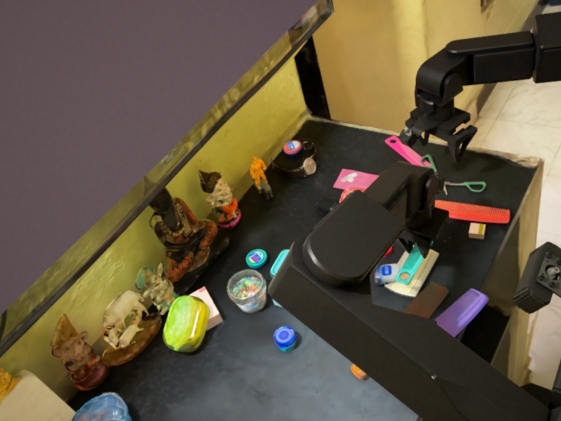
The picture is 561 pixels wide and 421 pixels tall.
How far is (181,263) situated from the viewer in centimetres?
113.5

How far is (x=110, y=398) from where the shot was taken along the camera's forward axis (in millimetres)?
971

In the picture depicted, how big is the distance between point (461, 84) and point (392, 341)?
606mm

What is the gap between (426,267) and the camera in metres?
1.064

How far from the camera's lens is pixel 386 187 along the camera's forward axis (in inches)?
32.29

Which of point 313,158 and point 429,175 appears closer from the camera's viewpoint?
point 429,175

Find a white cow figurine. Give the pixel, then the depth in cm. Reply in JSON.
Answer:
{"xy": [123, 347], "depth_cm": 104.9}

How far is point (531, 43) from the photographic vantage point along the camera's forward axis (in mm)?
989

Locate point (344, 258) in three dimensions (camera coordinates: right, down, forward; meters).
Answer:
(0.074, 0.055, 0.645)

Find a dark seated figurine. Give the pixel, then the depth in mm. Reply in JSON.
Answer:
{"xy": [191, 249], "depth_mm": 1156}

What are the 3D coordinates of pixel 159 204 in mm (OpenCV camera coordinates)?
(-230, -12, 1069)

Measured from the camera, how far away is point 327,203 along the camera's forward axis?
121.6cm

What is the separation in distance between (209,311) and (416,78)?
587 mm

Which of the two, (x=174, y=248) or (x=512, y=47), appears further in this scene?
(x=174, y=248)

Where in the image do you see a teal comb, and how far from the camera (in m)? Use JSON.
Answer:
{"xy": [417, 258], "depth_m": 1.033}

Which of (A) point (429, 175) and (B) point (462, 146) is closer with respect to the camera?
(A) point (429, 175)

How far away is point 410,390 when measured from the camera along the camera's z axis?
62.6 centimetres

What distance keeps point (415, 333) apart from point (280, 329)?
1.376ft

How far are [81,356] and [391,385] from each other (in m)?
0.602

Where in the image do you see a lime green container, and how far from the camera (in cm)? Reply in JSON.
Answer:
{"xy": [181, 311], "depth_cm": 105.6}

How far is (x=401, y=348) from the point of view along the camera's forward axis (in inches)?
24.01
